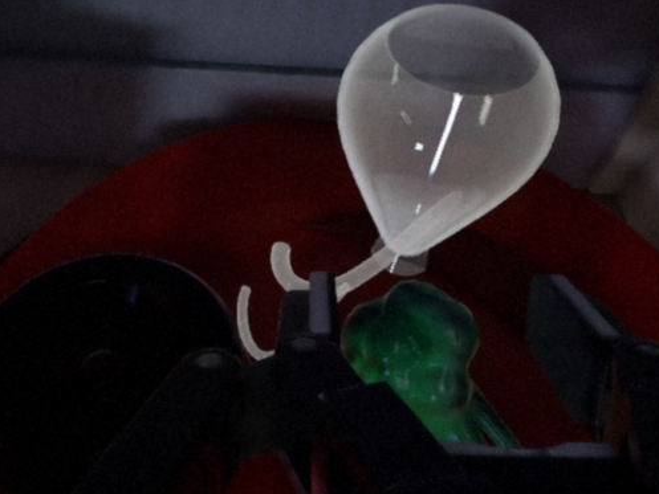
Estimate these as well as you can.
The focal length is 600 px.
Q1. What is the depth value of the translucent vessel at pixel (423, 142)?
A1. about 15.2 centimeters

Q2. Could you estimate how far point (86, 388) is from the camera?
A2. about 14.7 centimeters

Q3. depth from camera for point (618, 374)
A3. about 11.3 centimeters

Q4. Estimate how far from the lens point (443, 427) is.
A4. about 15.8 centimeters

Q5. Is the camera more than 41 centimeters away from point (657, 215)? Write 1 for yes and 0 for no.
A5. 0

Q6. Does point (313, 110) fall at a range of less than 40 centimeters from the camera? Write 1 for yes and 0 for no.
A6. 1

